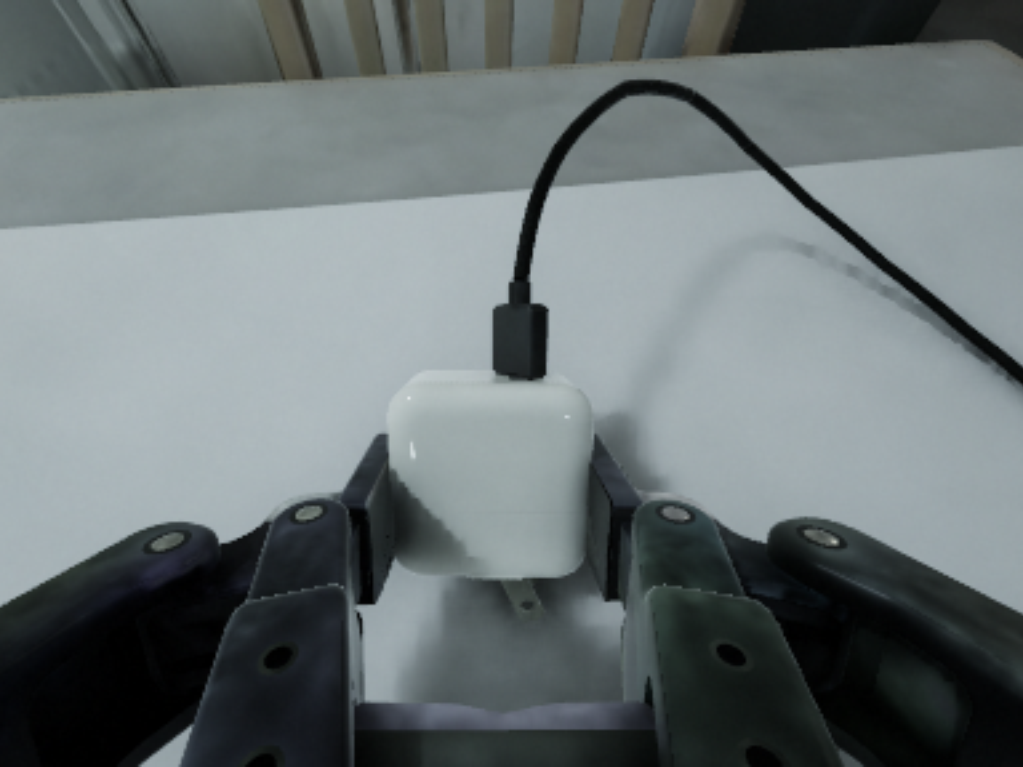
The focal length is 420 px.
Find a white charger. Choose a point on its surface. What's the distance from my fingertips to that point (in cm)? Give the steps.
Where the fingertips would meet: pixel (488, 467), depth ≈ 11.5 cm
White charger: pixel (507, 440), depth ≈ 8.8 cm
Forward = object depth - fingertip depth = 8.8 - 11.5 = -2.7 cm
Right of the fingertips ≈ 0.4 cm
Down from the fingertips ≈ -1.1 cm
Total distance = √(forward² + right² + down²) = √((-2.7)² + 0.4² + (-1.1)²) = 2.9 cm
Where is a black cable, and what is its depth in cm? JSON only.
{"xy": [1000, 355], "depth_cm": 14.3}
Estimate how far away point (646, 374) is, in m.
0.15
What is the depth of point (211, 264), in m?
0.20
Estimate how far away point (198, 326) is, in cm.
17.7
